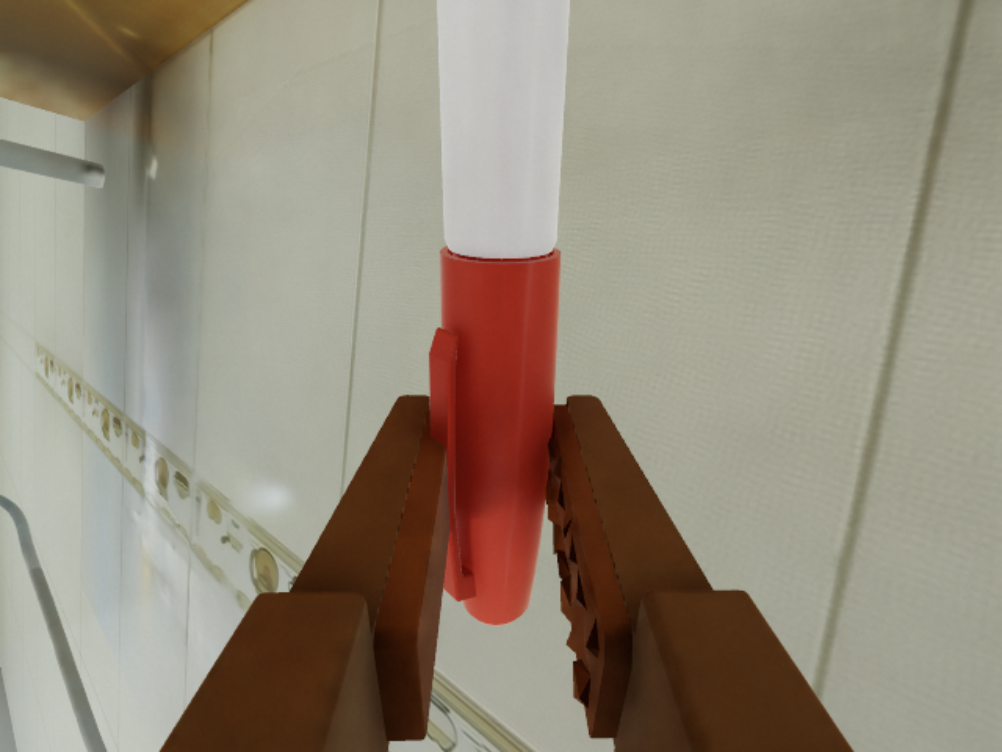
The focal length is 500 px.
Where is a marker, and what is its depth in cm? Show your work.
Position in the image: (515, 190)
Edges: (441, 130), (562, 130)
Apparent size = 562 - 441 = 121 px
Actual size ~ 1.1 cm
Depth = focal length * actual size / apparent size = 500 * 1.1 / 121 = 4.5 cm
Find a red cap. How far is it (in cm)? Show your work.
Position in the image: (495, 502)
Edges: (430, 432), (549, 438)
Apparent size = sqrt((549 - 430)**2 + (438 - 432)**2) = 119 px
Actual size ~ 1.4 cm
Depth = focal length * actual size / apparent size = 500 * 1.4 / 119 = 5.9 cm
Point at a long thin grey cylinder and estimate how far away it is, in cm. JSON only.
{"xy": [75, 697], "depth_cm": 31.2}
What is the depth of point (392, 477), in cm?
4.9
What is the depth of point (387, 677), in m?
0.035
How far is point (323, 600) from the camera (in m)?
0.031
